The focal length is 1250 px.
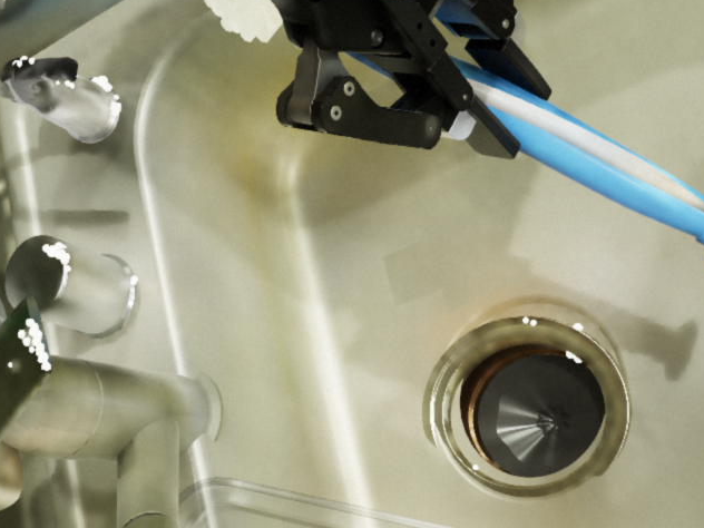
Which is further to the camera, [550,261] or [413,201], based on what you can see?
[413,201]

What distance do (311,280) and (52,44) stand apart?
211 mm

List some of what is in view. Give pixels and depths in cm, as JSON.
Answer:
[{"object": "blue dish brush", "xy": [568, 156], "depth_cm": 49.8}]

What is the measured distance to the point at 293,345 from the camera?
29.58 inches

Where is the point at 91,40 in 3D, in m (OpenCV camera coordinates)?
(-0.151, -0.130, 0.728)

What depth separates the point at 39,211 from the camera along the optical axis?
28.68 inches

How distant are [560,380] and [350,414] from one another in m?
0.126

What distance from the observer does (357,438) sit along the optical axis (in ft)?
2.423

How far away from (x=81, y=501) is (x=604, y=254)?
1.036 ft

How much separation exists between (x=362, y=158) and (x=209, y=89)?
4.17 inches

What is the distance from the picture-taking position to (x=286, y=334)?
751mm

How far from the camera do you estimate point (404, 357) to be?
2.418 feet

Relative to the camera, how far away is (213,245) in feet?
2.362

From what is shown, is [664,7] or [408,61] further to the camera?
[664,7]

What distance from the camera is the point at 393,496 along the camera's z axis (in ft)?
2.364

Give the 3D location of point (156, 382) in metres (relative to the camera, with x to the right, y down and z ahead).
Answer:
(-0.097, 0.059, 0.615)

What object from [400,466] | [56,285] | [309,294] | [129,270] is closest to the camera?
[56,285]

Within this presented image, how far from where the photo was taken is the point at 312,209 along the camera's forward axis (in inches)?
30.96
